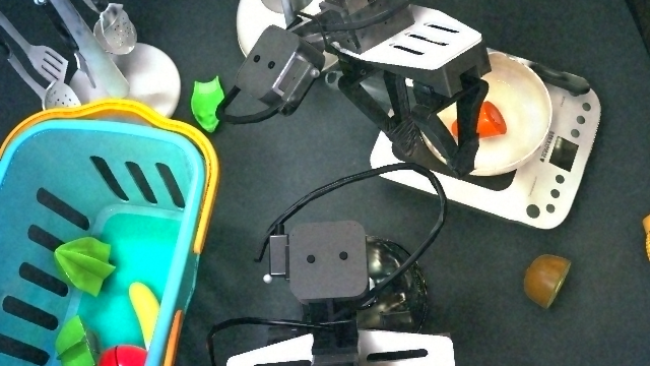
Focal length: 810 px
The camera is separated from the spot at (25, 185) by 698 mm.
Along the camera's viewing axis, the toy skimmer at (54, 94) is 794 mm out.
From the spot at (62, 354) to the spot at (439, 265) it is 338 mm.
